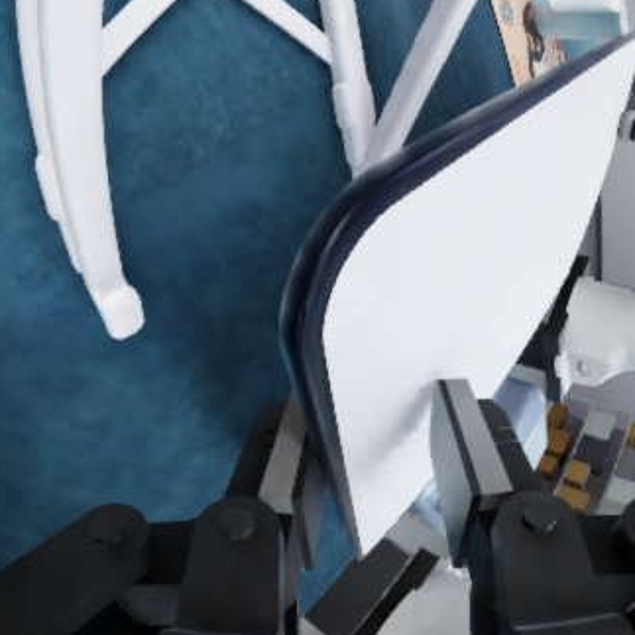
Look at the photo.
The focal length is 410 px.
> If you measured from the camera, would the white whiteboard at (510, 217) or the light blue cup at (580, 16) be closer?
The white whiteboard.
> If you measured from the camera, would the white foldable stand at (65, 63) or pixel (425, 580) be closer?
The white foldable stand at (65, 63).
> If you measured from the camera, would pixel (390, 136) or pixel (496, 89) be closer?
Pixel (390, 136).
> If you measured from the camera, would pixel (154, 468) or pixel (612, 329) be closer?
Pixel (154, 468).
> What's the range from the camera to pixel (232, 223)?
172 mm.
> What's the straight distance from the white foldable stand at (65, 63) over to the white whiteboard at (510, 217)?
95 mm.
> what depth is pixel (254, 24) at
146 mm.
